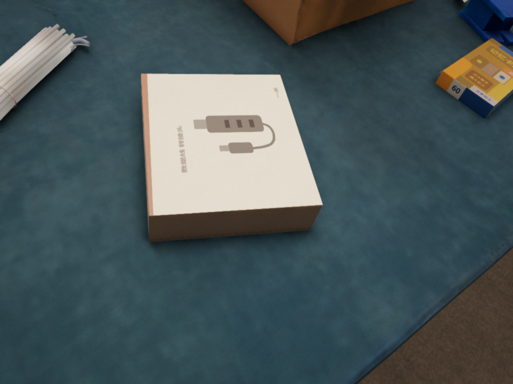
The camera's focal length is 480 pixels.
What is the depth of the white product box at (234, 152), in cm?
51.3
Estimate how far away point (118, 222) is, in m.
0.50
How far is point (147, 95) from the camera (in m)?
0.54
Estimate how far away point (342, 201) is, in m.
0.56
